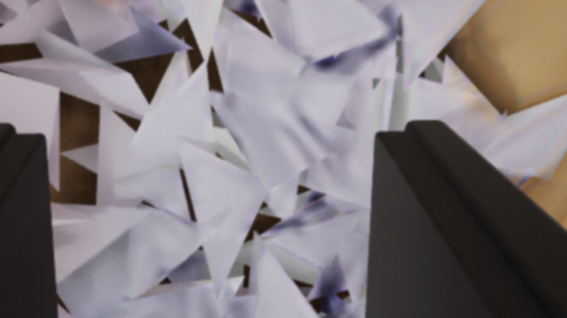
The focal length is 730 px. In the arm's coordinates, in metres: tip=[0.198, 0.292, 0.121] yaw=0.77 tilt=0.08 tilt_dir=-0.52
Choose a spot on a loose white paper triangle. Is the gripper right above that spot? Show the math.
Loose white paper triangle: pixel (437, 12)
Where the gripper would land: (204, 72)
Offset right in the picture: about 0.040 m
Offset up in the picture: about 0.007 m
Picture right, in the arm's axes = (cos(yaw), sin(yaw)) = (cos(0.77), sin(0.77)) = (0.718, 0.696)
Picture up, in the arm's axes = (-sin(yaw), cos(yaw)) = (-0.696, 0.718)
Move = offset right * picture right + offset up * picture up = 0.040 * (0.718, 0.696) + 0.007 * (-0.696, 0.718) = (0.024, 0.033) m
New position = tip + move = (0.198, 0.292) + (0.024, 0.033) = (0.222, 0.325) m
Distance to move = sqrt(0.024^2 + 0.033^2) = 0.041 m
Lined up (within 0.02 m)? 0.041 >= 0.02, so no
